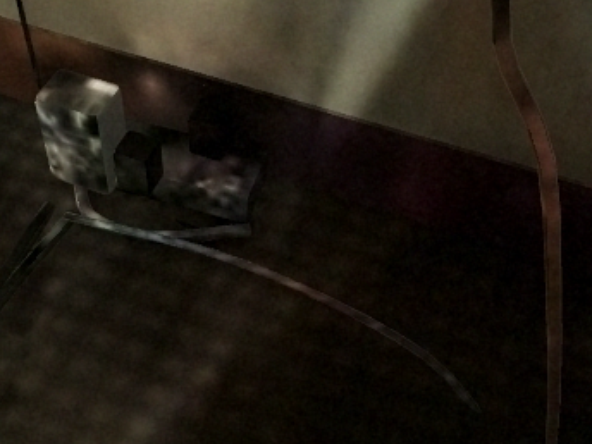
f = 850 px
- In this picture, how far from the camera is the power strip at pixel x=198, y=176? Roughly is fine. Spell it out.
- sixty-four centimetres
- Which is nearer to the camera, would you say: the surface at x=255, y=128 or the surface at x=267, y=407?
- the surface at x=267, y=407
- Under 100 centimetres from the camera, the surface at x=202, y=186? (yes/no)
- yes
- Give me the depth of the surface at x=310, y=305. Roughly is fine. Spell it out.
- sixty-one centimetres
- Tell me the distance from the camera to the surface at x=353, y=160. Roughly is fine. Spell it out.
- sixty-five centimetres
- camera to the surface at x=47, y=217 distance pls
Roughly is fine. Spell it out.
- sixty-four centimetres
